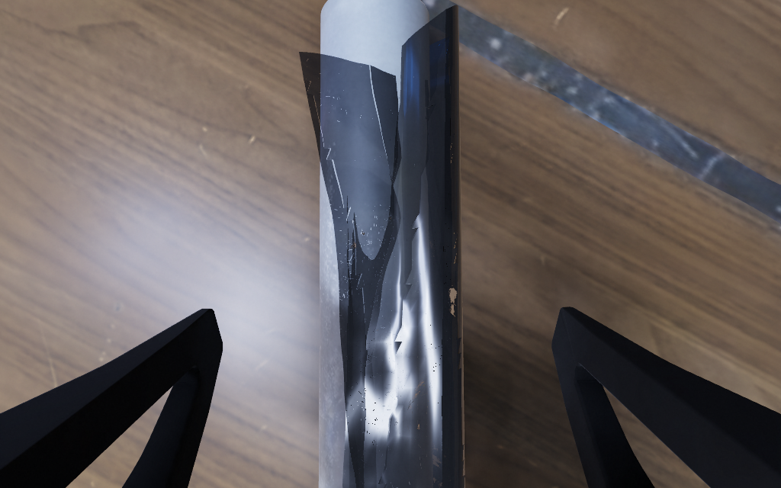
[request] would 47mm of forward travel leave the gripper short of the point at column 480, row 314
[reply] Yes.
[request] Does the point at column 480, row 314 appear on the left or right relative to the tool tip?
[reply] Right.
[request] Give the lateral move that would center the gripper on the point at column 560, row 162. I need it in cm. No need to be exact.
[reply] Right: 8cm.
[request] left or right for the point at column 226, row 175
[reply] Left.
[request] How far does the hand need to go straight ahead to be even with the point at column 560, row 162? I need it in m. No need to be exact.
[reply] 0.11m.
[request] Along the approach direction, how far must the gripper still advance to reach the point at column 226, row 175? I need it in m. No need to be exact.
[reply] 0.10m.
